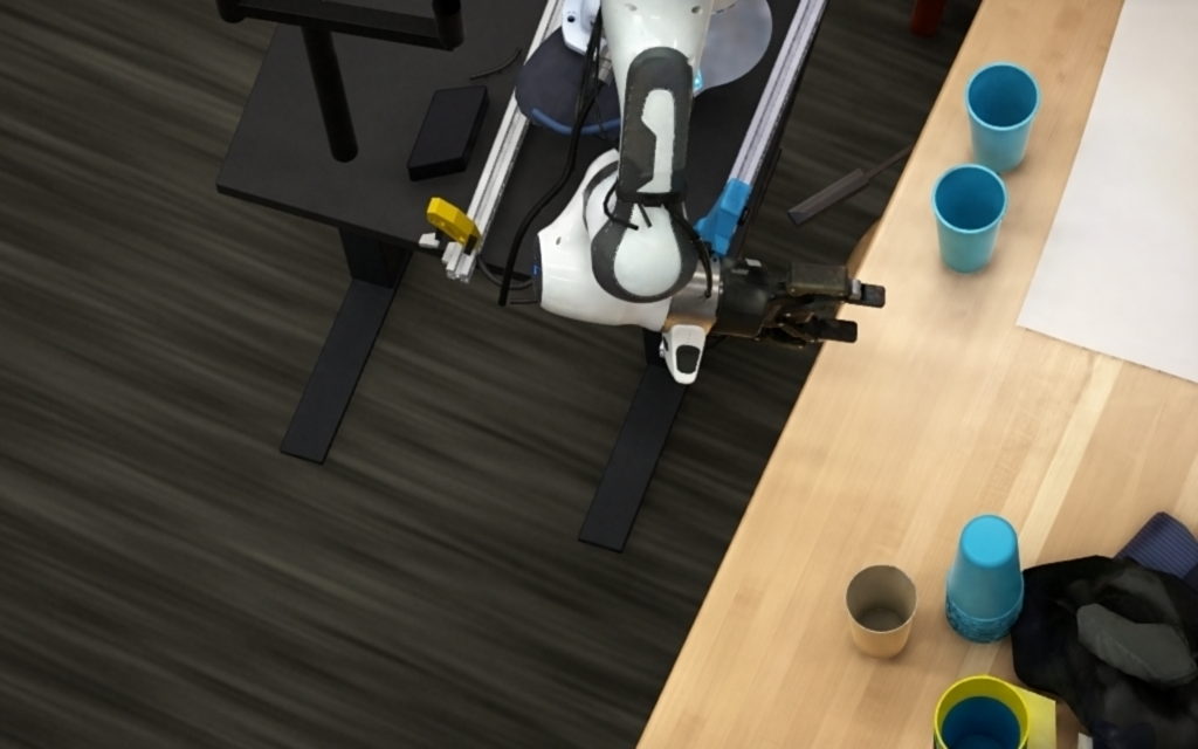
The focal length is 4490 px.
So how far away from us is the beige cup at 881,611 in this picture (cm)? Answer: 451 cm
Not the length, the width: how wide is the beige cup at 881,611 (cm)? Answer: 7 cm
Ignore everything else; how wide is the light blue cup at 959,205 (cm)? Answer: 7 cm
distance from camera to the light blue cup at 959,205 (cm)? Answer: 462 cm
